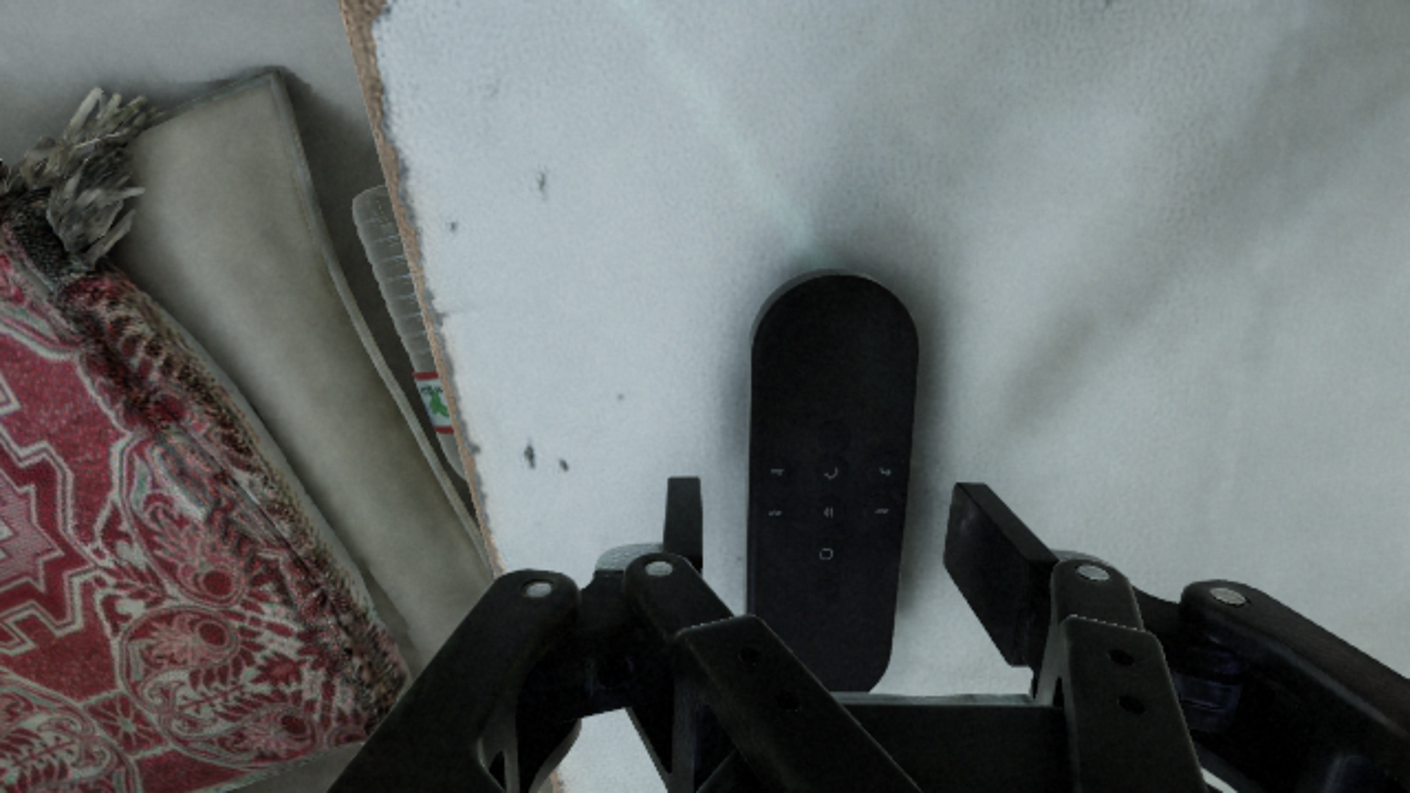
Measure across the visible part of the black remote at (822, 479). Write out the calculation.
True size ≈ 3.7 cm
Endpoints: (744, 478), (909, 482)
Size in pixels = √((909 - 744)² + (482 - 478)²) = 165 px
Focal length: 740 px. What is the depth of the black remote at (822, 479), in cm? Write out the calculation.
Distance = focal length · true size / size in pixels = 740 · 3.7 / 165 = 16.6 cm
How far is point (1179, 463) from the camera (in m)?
0.184
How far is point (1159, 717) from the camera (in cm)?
8.4
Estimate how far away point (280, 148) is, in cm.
37.3
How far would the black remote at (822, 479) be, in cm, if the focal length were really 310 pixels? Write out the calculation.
Distance = focal length · true size / size in pixels = 310 · 3.7 / 165 = 7.0 cm
